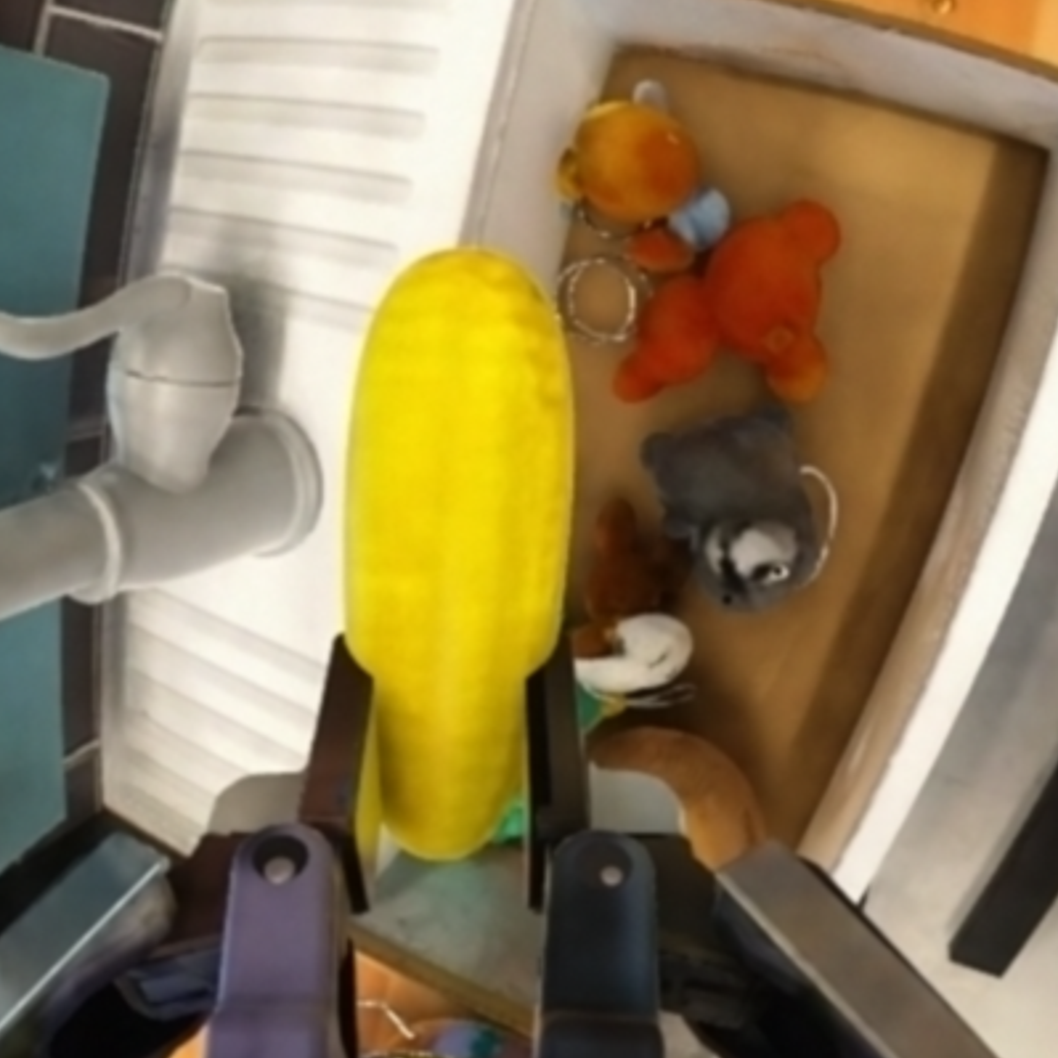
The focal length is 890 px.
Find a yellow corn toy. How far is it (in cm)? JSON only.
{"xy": [436, 375], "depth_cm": 11.3}
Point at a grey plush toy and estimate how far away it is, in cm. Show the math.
Position in the image: (759, 534)
Opposite edges: (716, 416), (778, 601)
Apparent size = √((778 − 716)² + (601 − 416)²) = 195 px
Actual size ≈ 5.9 cm
Depth = focal length × actual size / apparent size = 890 × 5.9 / 195 = 26.9 cm
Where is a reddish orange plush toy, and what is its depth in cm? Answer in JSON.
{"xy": [688, 324], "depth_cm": 24.9}
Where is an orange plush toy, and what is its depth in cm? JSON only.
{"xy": [637, 173], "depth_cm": 24.6}
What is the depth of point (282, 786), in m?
0.109
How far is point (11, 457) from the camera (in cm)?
20.5
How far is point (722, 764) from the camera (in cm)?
28.6
